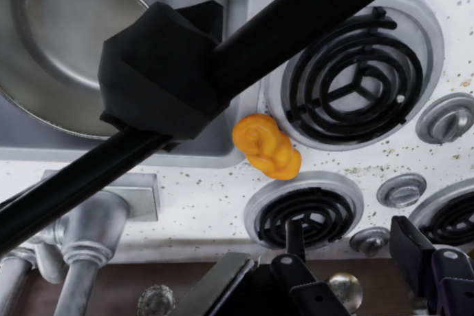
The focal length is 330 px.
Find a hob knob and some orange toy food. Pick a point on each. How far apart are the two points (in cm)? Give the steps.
Hob knob: pixel (401, 195), depth ≈ 34.7 cm
Orange toy food: pixel (284, 158), depth ≈ 27.2 cm
Offset in the image plane ≈ 13.1 cm
Depth offset = 34.7 - 27.2 = 7.5 cm
Total distance = √(offset in the image plane² + depth offset²) = √(13.1² + 7.5²) = 15.1 cm
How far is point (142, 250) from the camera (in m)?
0.38
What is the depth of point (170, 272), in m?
0.40
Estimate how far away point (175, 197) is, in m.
0.32
